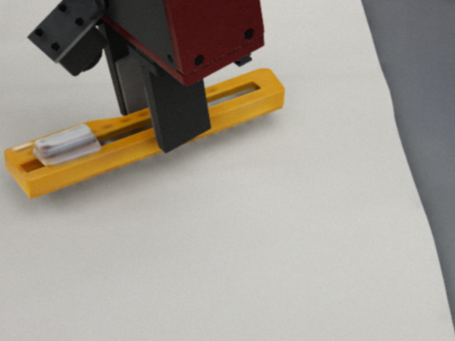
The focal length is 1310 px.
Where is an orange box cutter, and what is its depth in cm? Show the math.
Location: (135, 136)
Opposite edges: (73, 126), (90, 177)
Size in the image = sqrt((90 - 73)^2 + (177 - 126)^2) = 54 px
Physical size: about 2.7 cm
Depth = focal length * physical size / size in the image = 1310 * 2.7 / 54 = 65.5 cm
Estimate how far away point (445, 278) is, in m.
0.617
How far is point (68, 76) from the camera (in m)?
0.757
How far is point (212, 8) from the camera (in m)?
0.557
